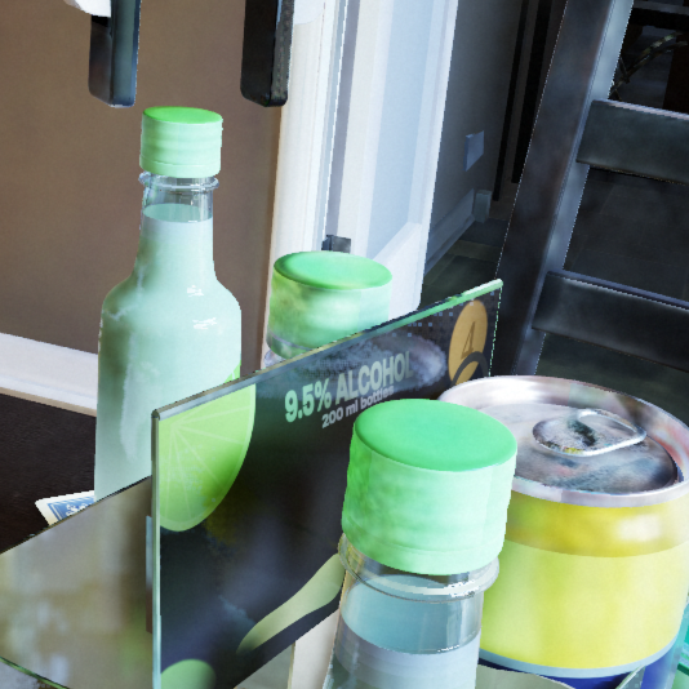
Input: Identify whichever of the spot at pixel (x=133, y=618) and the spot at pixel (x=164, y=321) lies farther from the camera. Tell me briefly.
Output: I'd go with the spot at pixel (x=164, y=321).
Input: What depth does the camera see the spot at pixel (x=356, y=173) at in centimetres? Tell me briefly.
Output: Roughly 216.8 centimeters.
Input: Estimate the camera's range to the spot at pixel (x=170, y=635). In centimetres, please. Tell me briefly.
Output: 20.1 centimeters, roughly.
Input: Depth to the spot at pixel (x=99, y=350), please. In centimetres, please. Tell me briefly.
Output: 41.9 centimeters or so.
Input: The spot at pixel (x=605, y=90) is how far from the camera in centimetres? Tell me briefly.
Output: 91.4 centimeters, roughly.
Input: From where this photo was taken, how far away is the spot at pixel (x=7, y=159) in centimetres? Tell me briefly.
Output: Approximately 220.3 centimeters.
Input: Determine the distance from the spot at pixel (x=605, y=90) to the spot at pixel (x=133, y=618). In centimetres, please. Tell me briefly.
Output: Looks like 71.2 centimeters.
